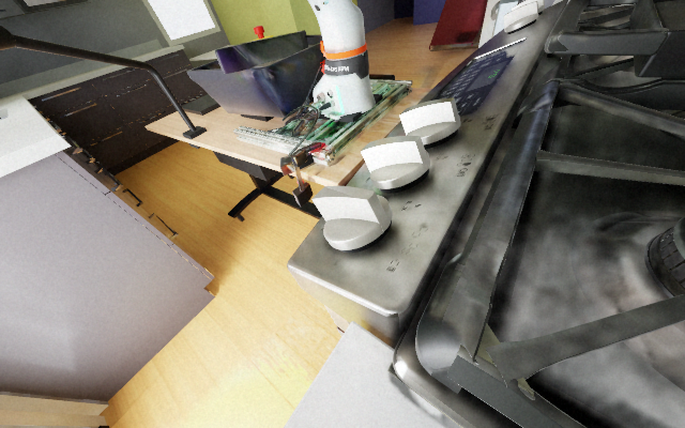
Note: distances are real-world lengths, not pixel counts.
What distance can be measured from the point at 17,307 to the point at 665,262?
132.8 centimetres

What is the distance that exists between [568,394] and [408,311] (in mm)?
102

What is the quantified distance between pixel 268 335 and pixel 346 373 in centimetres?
108.7

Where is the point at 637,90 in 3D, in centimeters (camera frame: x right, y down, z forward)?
(24.1, -10.1, 18.4)

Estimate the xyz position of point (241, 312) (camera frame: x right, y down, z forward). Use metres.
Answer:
(-0.512, 0.501, 1.139)

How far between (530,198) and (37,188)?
3.703ft

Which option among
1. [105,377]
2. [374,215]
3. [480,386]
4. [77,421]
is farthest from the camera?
[105,377]

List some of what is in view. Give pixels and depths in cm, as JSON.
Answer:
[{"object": "range knob", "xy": [424, 119], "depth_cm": 22.1}]

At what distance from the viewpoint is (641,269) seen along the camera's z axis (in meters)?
0.146

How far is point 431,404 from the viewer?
4.16 inches

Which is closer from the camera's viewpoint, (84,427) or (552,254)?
(552,254)

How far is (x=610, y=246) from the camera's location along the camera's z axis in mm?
164

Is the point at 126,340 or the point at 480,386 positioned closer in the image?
the point at 480,386

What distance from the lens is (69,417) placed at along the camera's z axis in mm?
826

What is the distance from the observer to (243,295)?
120.5 cm

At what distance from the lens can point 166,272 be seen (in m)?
0.987

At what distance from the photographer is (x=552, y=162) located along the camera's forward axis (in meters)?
0.141

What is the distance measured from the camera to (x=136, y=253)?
878 mm
